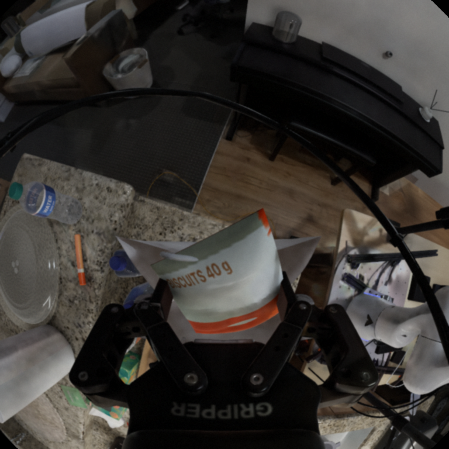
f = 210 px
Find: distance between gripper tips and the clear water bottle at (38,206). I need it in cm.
36.2
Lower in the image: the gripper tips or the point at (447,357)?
the point at (447,357)
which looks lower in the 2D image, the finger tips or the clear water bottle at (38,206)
the finger tips
